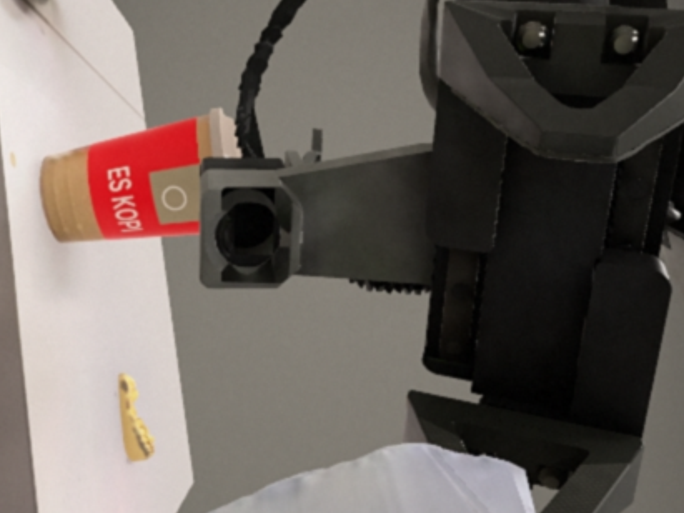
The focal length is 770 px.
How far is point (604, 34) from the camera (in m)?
0.192
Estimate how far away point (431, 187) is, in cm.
22.8
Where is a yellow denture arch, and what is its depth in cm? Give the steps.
Pixel: (132, 430)
Edges: (130, 376), (141, 461)
Size in the image = sqrt((141 - 130)**2 + (461 - 376)**2) = 86 px
Real size ~ 6.6 cm
Distance = focal length * real size / size in the image = 770 * 6.6 / 86 = 59.1 cm
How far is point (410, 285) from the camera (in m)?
0.272
